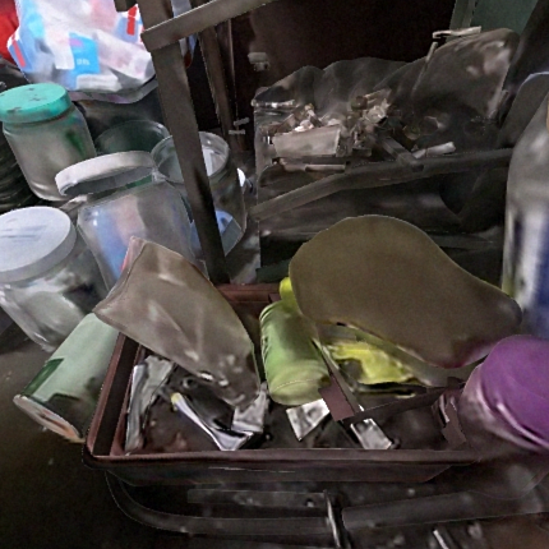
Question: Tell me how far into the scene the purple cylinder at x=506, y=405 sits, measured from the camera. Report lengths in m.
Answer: 0.227 metres

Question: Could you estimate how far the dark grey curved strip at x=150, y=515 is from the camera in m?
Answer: 0.273 metres

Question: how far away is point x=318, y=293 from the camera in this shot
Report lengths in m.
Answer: 0.281 metres

